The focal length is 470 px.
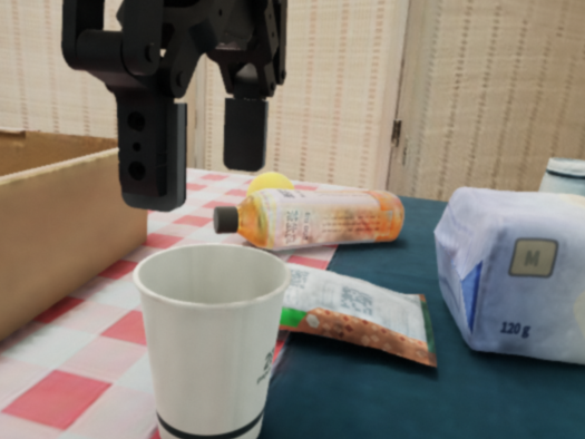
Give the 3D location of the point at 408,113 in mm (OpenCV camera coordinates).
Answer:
(198, -182, 800)

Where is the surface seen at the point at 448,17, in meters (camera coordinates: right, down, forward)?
(0.257, -0.333, 0.770)

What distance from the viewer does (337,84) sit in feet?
2.79

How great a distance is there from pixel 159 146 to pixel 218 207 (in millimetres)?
323

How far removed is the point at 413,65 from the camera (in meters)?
0.78

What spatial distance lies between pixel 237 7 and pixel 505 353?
11.29 inches

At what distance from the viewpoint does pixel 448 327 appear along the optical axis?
14.27 inches

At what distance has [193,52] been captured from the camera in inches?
6.09

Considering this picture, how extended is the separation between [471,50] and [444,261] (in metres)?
0.57

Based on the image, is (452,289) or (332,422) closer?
(332,422)

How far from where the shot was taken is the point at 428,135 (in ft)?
2.70

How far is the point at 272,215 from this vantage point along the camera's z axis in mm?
468

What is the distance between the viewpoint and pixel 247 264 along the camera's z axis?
25.2cm

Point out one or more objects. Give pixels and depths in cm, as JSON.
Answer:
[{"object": "white paper cup", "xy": [216, 290], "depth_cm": 25.7}, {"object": "snack bag", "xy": [339, 298], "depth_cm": 32.6}, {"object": "tissue pack", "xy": [529, 242], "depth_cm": 29.3}, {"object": "orange drink bottle", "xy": [378, 222], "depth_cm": 51.5}]

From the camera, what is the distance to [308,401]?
267 millimetres

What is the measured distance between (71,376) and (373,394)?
0.583 feet

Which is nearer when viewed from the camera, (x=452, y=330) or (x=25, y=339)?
(x=25, y=339)

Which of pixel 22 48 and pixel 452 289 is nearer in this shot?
pixel 452 289
